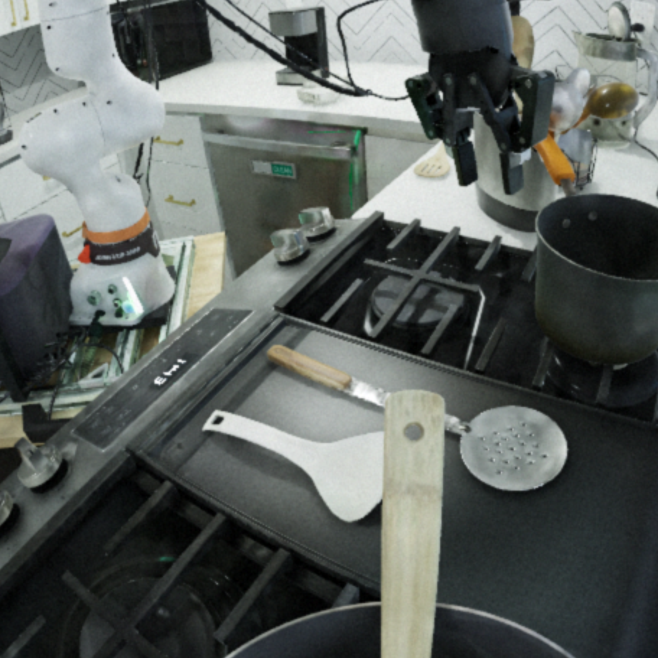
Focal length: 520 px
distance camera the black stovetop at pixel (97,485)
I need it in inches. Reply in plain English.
From where the picture was taken, the black stovetop at pixel (97,485) is about 16.4 inches away.
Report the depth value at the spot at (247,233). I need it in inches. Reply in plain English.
The spot at (247,233) has a depth from the camera of 70.4 inches.
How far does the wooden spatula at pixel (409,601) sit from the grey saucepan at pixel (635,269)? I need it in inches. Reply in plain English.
As the crow flies, the grey saucepan at pixel (635,269) to the wooden spatula at pixel (409,601) is 19.1 inches.
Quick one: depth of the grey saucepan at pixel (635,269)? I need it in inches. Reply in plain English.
From the viewpoint of this photo, the grey saucepan at pixel (635,269) is 20.4 inches away.
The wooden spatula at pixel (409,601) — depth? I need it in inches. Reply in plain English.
In camera coordinates, the wooden spatula at pixel (409,601) has a depth of 7.7 inches.
